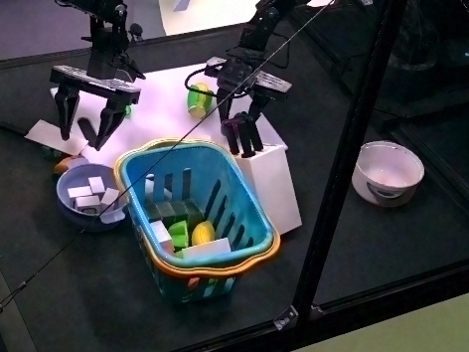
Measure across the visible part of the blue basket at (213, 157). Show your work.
True size ≈ 20.0 cm
Edges: (143, 253), (251, 188)
Size in pixels = √((251 - 143)² + (253 - 188)²) = 126 px
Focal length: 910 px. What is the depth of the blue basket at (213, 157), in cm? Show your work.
Distance from the camera = focal length · true size / size in pixels = 910 · 20.0 / 126 = 144.4 cm
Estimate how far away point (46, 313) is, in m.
1.316
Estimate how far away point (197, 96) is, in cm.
165.5
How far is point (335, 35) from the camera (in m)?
1.937
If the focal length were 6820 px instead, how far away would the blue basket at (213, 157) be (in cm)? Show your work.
Distance from the camera = focal length · true size / size in pixels = 6820 · 20.0 / 126 = 1082.5 cm
